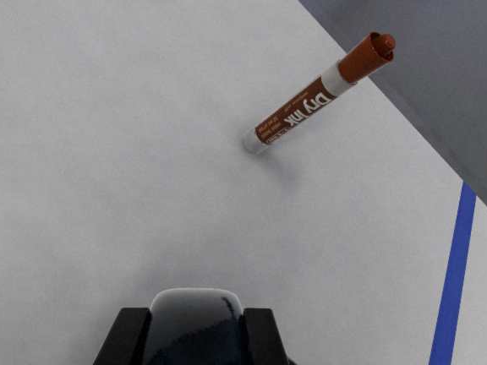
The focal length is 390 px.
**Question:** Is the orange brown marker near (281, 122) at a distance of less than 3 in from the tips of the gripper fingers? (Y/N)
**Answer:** N

